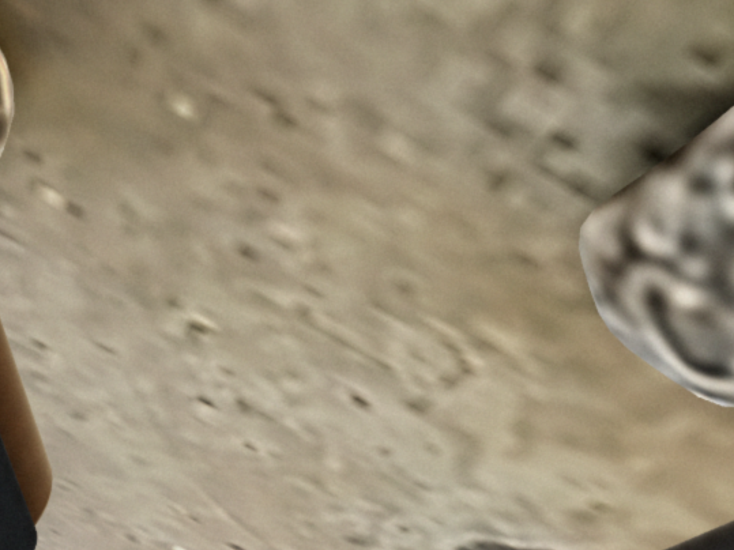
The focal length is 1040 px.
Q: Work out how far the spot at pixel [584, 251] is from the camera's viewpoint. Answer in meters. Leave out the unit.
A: 0.092
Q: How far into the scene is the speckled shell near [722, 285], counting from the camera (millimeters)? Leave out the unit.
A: 83
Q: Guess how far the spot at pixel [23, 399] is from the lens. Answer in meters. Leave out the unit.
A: 0.088
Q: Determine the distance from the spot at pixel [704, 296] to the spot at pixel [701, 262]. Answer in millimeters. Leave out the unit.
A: 3
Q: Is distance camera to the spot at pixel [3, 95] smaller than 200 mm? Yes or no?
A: yes
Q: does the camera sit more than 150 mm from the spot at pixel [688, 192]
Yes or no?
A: no
